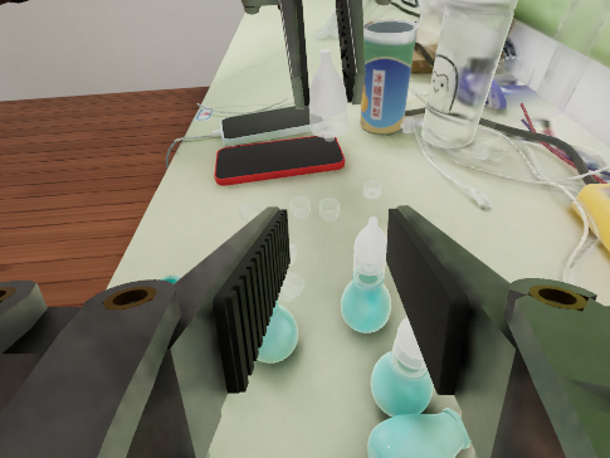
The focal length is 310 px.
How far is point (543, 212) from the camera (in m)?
0.31
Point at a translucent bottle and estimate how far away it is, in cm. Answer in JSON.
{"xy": [469, 57], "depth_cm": 32.0}
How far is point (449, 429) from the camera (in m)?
0.17
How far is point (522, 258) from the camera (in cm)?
27.4
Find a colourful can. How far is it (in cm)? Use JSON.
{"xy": [382, 78], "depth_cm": 37.6}
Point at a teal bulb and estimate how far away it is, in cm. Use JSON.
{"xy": [372, 313], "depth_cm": 20.9}
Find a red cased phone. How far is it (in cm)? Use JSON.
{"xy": [278, 165], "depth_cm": 37.2}
